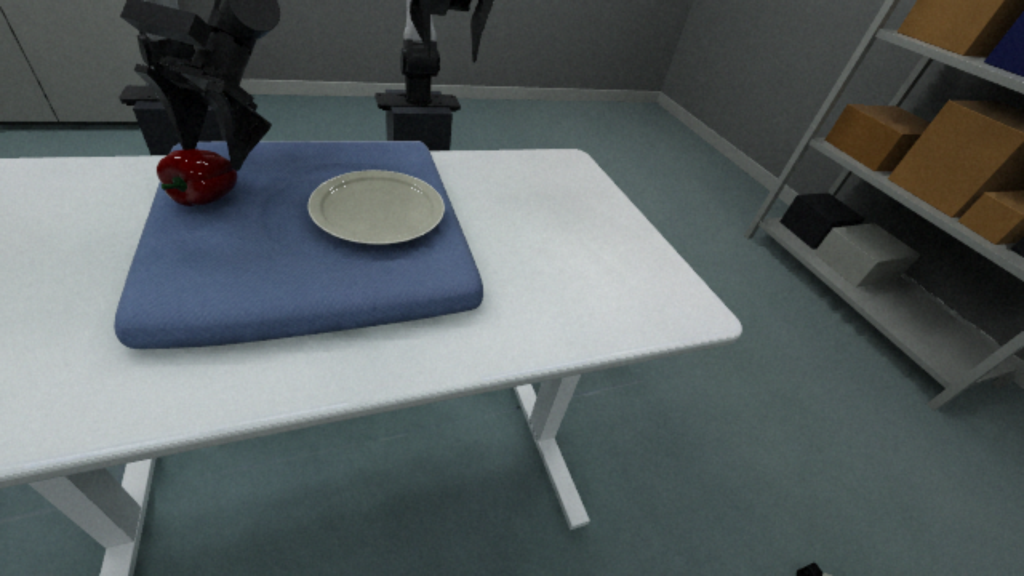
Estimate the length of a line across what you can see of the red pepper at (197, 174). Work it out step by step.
True size ≈ 7.6 cm
Edge pixels: (195, 148), (200, 204)
Apparent size = √((200 − 195)² + (204 − 148)²) = 56 px
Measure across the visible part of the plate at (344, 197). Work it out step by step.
True size ≈ 19.3 cm
Edge pixels: (309, 207), (444, 207)
Apparent size = 444 − 309 = 135 px
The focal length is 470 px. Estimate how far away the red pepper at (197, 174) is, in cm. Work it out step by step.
Depth = focal length × true size / apparent size = 470 × 7.6 / 56 = 63.8 cm
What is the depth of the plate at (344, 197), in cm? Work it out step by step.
Depth = focal length × true size / apparent size = 470 × 19.3 / 135 = 67.2 cm
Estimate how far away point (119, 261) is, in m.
0.624
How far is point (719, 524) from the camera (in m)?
1.241
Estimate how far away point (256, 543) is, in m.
1.046
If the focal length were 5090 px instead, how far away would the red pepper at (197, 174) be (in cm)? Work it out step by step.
Depth = focal length × true size / apparent size = 5090 × 7.6 / 56 = 690.8 cm
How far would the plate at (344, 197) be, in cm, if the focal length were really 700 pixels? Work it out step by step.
Depth = focal length × true size / apparent size = 700 × 19.3 / 135 = 100.1 cm
